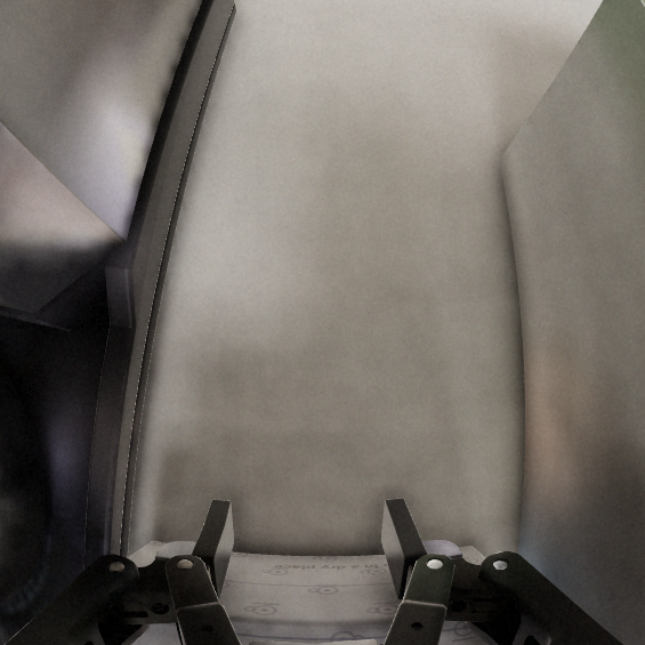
Looking at this photo, what's the depth of the spot at (x=303, y=136)? Answer in millimeters. Tell me briefly.
Somewhere near 210 millimetres.
What distance is the spot at (x=411, y=476) from the camera at? Answer in millimeters. Tell me briefly.
183 millimetres or so.
In this photo, does the spot at (x=54, y=169) lie less than 60 millimetres from the point the shot was taken from? Write 1 for yes and 0 for no.
0
What's the camera depth reading for the spot at (x=73, y=40)? Answer in millimeters. Answer in a sentence.
It's roughly 87 millimetres from the lens.
What distance is the spot at (x=79, y=522) from the camera at? Answer in millimeters. Tell me briefly.
Around 162 millimetres.
Would the spot at (x=473, y=605) be more than 200 millimetres from the camera in this shot? Write 1 for yes and 0 for no.
0
How far back from the lens is the spot at (x=396, y=64)? Answer in millimeters. Tell me briefly.
Close to 220 millimetres.
